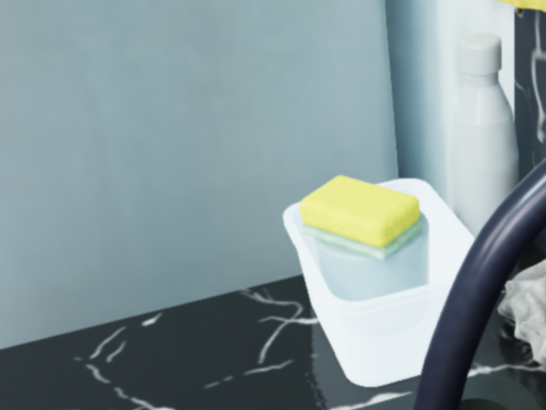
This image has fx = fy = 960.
Seen from the camera, pixel (x=460, y=86) lies at a depth of 89.3 cm.
Seen from the camera, pixel (x=135, y=386) lies at a depth of 68.1 cm.
Seen from the camera, pixel (x=144, y=52) lies at a depth of 83.4 cm.
Seen from the camera, the yellow sponge at pixel (x=384, y=216) lies at a depth of 63.7 cm.
Seen from the camera, pixel (x=521, y=36) lies at a depth of 71.0 cm.
